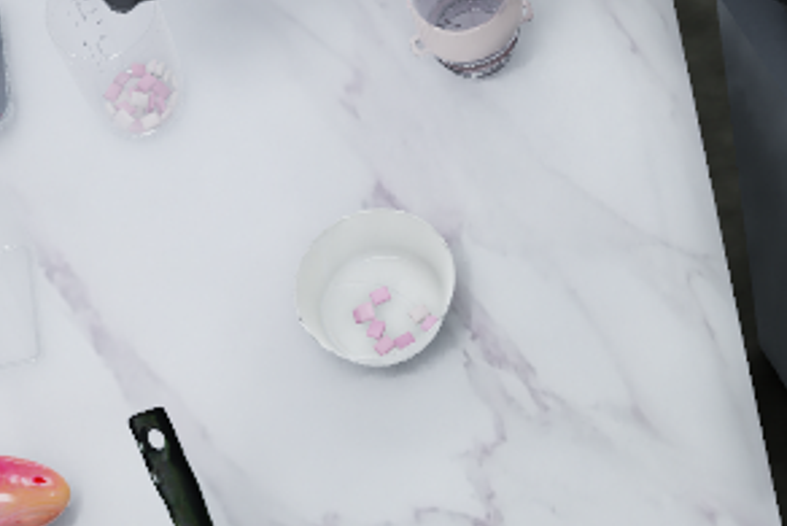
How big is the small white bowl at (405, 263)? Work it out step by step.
Physical size ≈ 11.9 cm
Edge pixels: (339, 355), (410, 213)
Size in the image = √((410 - 339)² + (355 - 213)²) = 159 px
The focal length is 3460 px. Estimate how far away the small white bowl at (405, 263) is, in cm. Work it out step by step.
Distance from the camera = focal length · physical size / size in the image = 3460 · 11.9 / 159 = 259.0 cm
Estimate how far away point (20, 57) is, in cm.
275.3
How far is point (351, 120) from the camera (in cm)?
267.2
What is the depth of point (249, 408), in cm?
258.7
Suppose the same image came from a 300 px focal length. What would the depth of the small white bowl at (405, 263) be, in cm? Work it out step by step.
Distance from the camera = focal length · physical size / size in the image = 300 · 11.9 / 159 = 22.5 cm
